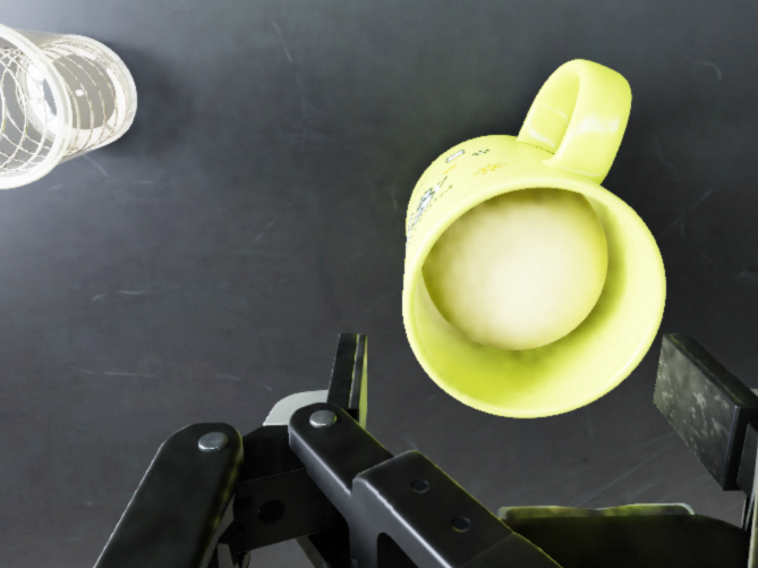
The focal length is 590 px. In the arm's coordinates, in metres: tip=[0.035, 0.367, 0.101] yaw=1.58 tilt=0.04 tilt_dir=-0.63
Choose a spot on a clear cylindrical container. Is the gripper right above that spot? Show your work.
Clear cylindrical container: pixel (44, 83)
Spot straight below the gripper: (487, 290)
Error right in the image ≈ -0.184 m
Error up in the image ≈ 0.063 m
Image right, in the arm's axes = (cos(yaw), sin(yaw)) = (cos(1.58), sin(1.58)) = (-0.009, 1.000)
Image up, in the arm's axes = (-sin(yaw), cos(yaw)) = (-1.000, -0.009)
Move = error right * image right + error up * image up = -0.184 * (-0.009, 1.000) + 0.063 * (-1.000, -0.009) = (-0.061, -0.185) m
Target = tip + move = (0.035, 0.367) + (-0.061, -0.185) = (-0.026, 0.182) m
Distance to move = sqrt((-0.061)^2 + (-0.185)^2) = 0.195 m
Lined up (within 0.02 m)? 0.195 >= 0.02, so no
